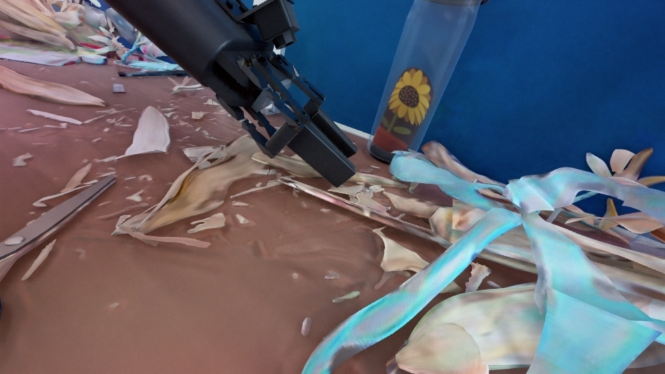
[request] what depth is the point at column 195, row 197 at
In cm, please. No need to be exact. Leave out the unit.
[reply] 15
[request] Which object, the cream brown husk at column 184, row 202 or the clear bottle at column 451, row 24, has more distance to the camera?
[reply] clear bottle
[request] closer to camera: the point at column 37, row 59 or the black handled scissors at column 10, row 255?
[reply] black handled scissors at column 10, row 255
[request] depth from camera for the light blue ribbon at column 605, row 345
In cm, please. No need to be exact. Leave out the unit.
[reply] 8
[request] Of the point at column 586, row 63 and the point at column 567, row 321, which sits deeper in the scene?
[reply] point at column 586, row 63
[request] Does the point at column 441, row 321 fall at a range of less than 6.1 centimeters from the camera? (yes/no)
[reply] No.
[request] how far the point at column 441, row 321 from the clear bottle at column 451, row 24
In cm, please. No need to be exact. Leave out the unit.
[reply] 22
